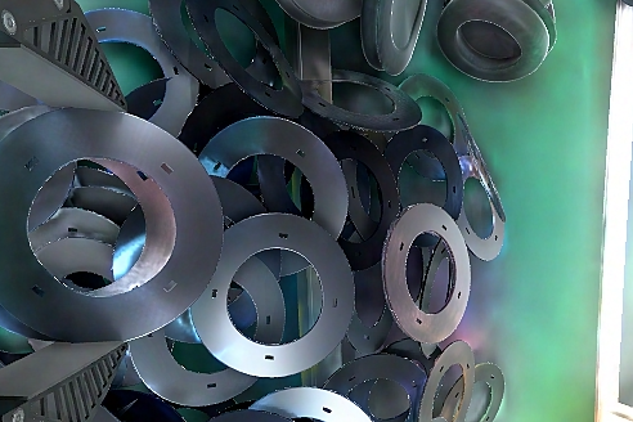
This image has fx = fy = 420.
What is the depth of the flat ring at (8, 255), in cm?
17.2
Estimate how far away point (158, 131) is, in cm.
17.8
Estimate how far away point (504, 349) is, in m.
0.458
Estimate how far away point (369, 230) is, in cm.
31.0
